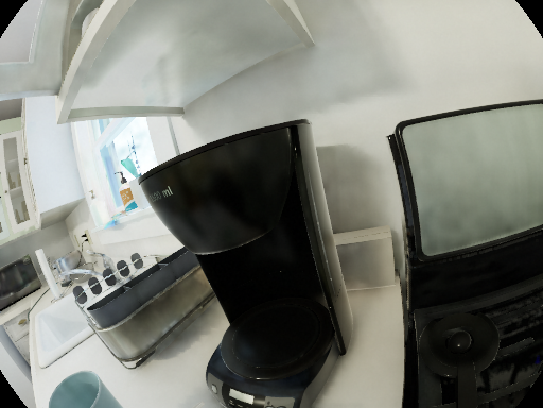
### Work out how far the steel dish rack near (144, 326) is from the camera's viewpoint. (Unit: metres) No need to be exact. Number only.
0.29

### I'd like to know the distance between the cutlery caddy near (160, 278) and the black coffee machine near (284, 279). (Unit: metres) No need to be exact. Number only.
0.23

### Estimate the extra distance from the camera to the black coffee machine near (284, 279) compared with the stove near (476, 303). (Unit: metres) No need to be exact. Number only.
0.18

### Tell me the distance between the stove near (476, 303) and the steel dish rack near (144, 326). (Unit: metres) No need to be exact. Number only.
0.51

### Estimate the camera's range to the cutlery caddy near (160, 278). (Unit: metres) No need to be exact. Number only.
0.36

